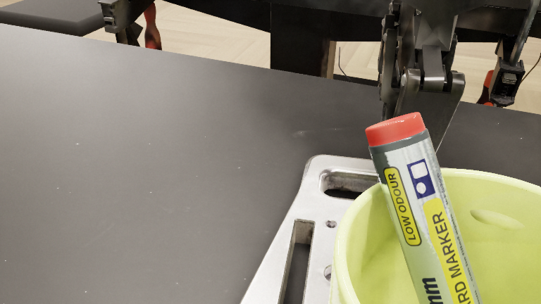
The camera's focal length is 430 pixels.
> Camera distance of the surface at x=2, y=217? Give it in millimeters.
291 mm
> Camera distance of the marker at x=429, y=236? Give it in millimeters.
121 mm
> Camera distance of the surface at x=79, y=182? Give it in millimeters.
322 mm
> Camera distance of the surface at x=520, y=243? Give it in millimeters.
147 mm
